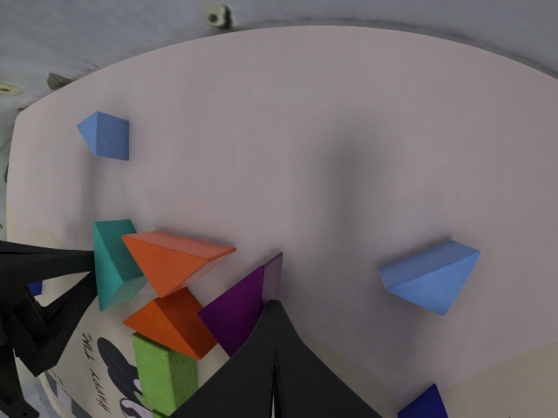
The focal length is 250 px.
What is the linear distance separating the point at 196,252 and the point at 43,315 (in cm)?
11.6

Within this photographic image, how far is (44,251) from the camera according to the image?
9.4cm

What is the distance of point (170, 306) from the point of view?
0.11m

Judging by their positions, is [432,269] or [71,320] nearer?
[432,269]

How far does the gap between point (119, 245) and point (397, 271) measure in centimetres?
13.9

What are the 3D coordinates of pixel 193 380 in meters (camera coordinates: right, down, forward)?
(-0.054, 0.109, 0.127)

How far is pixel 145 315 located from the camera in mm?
106

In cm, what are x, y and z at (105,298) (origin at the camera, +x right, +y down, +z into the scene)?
(-9.9, 5.1, 11.4)

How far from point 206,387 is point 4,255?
12.4cm

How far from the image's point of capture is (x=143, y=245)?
0.341 feet

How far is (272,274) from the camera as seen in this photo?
0.330 ft

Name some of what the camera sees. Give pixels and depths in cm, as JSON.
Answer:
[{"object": "orange triangular block", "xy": [178, 270], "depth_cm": 9.9}, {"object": "light blue triangular block", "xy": [441, 285], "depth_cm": 7.1}]

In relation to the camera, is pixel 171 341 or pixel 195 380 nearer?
pixel 171 341

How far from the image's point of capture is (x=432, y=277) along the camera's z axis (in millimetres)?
72

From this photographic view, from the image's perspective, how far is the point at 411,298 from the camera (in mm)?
74

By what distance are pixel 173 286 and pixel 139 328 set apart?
0.137ft

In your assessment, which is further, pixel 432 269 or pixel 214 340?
pixel 214 340

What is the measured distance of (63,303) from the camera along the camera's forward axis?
0.342 ft
